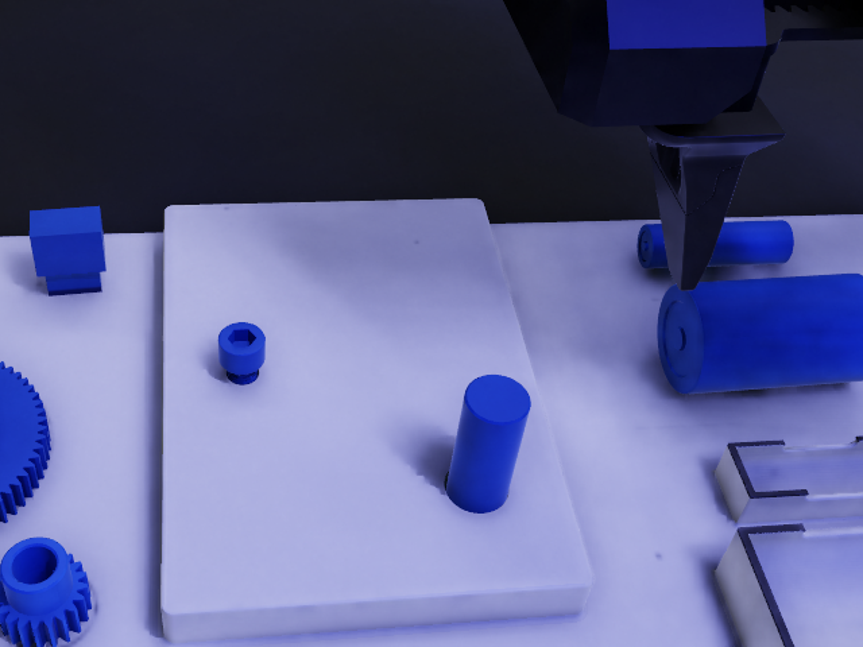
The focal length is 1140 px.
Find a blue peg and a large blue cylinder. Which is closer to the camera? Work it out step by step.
Blue peg: pixel (484, 438), depth ≈ 27.3 cm
Large blue cylinder: pixel (794, 332), depth ≈ 32.7 cm
Depths: 27.3 < 32.7
Closer: blue peg
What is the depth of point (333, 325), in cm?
33.7
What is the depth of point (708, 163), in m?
0.271
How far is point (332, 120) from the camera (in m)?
0.442
